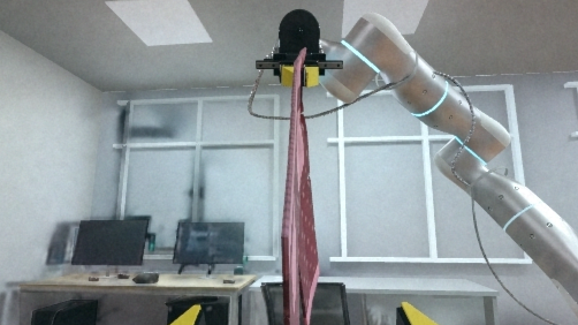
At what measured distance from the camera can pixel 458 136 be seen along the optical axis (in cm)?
81.7

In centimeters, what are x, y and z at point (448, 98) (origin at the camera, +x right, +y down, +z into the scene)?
(34.8, -14.0, 75.0)

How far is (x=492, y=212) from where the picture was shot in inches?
30.75

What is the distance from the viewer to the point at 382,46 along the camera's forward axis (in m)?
0.67

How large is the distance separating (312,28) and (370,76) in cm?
21.3

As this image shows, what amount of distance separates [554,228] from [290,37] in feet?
2.09

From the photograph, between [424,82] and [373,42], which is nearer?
[373,42]

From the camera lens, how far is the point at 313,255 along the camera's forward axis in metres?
0.52

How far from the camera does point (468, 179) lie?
82.3cm

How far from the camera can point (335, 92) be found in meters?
0.71

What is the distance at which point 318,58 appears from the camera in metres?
0.54

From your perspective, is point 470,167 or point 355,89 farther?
point 470,167

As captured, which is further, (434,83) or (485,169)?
(485,169)

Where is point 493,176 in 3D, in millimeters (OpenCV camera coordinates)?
(472, 33, 793)

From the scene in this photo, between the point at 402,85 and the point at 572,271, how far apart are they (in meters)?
0.48

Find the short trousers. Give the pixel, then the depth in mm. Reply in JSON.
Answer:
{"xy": [302, 250], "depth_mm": 439}

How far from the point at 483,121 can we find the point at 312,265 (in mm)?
559

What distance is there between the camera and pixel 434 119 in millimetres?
776
